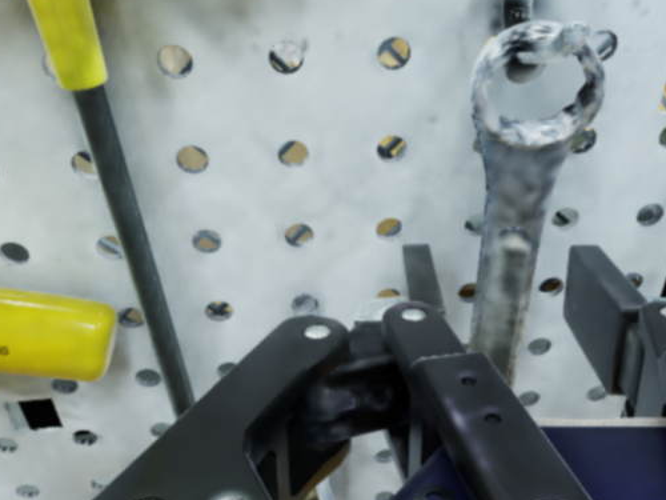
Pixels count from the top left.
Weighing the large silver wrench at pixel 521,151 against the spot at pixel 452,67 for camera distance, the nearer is the large silver wrench at pixel 521,151.
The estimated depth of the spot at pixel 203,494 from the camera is three inches.
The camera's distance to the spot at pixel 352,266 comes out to seven inches.
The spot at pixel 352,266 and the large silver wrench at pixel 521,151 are three inches apart.
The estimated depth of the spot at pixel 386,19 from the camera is six inches.
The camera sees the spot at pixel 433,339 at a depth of four inches.
